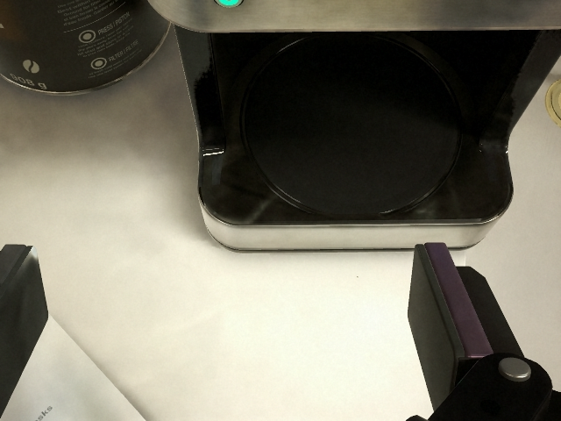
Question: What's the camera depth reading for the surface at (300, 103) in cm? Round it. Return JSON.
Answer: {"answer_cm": 42}

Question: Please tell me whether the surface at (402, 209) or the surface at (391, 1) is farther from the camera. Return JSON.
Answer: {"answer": "surface at (402, 209)"}

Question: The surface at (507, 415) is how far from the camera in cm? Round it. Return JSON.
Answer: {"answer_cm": 9}

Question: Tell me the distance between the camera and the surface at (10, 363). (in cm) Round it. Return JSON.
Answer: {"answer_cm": 13}

